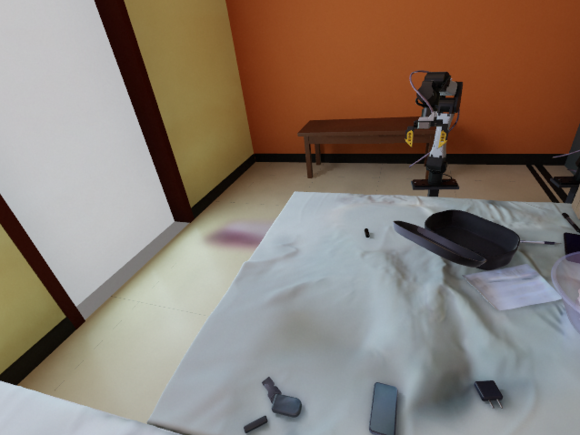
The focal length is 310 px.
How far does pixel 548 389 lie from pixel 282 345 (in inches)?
24.69

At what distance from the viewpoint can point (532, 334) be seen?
31.86 inches

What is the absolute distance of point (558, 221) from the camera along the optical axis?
3.946 feet

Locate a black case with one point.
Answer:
(455, 234)

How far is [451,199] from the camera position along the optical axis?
1.424m

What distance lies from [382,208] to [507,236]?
495 mm

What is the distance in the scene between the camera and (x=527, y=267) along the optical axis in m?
1.009

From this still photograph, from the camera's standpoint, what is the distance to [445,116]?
4.499 feet

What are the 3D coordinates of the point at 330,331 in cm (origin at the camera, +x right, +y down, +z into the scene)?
(11.7, 33.1, 89.4)

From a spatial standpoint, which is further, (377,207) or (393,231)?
(377,207)

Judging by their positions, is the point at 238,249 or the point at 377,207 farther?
the point at 238,249

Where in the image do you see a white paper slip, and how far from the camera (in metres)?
(520, 290), 0.932 metres

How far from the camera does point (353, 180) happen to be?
2851 mm

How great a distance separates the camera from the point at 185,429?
720mm

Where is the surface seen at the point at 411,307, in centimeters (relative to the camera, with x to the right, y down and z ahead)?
(36.5, 26.9, 92.8)

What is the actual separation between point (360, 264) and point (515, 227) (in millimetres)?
642

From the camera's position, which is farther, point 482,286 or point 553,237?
point 553,237

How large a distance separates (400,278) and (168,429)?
783 mm

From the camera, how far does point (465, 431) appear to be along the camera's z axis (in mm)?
640
